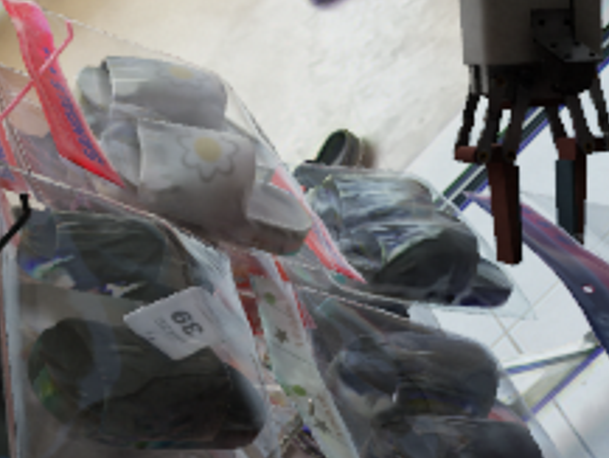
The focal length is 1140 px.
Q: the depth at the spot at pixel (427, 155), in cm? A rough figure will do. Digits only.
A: 185
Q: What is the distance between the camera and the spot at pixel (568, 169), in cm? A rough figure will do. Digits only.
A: 69
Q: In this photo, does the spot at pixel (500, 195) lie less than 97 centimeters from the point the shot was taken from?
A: Yep
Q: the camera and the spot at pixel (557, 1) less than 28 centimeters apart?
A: Nope
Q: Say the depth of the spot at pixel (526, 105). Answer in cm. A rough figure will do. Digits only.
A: 67
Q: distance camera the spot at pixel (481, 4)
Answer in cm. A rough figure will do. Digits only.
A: 65
